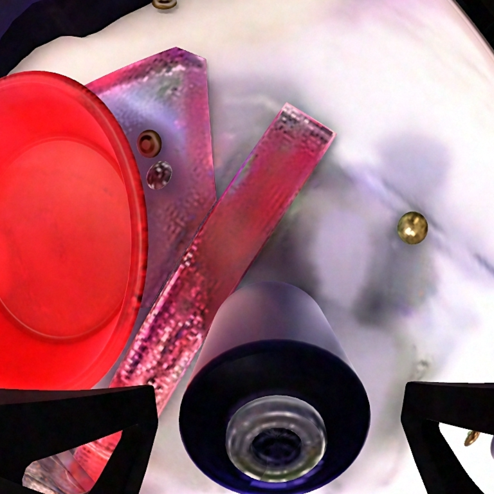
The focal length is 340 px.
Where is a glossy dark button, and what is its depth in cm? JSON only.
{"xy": [164, 171], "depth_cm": 15.6}
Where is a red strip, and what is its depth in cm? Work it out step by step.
Location: (254, 208)
Edge pixels: (191, 241), (245, 274)
Span in pixels = √((245 − 191)² + (274 − 241)²) = 63 px
True span ≈ 3.1 cm
Depth = focal length × true span ÷ span in pixels = 340 × 3.1 ÷ 63 = 16.7 cm
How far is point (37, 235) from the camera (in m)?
0.163
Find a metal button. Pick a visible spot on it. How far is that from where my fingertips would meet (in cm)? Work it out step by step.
Where the fingertips would meet: pixel (282, 409), depth ≈ 9.2 cm
Metal button: pixel (407, 228), depth ≈ 16.1 cm
Ahead = object depth − fingertip depth = 16.1 − 9.2 = 6.9 cm
Right of the fingertips ≈ 6.8 cm
Down from the fingertips ≈ -5.7 cm
Total distance = √(ahead² + right² + down²) = √(6.9² + 6.8² + (-5.7)²) = 11.2 cm
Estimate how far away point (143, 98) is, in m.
0.162
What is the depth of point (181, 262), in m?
0.164
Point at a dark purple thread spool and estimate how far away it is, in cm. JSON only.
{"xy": [294, 413], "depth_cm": 7.4}
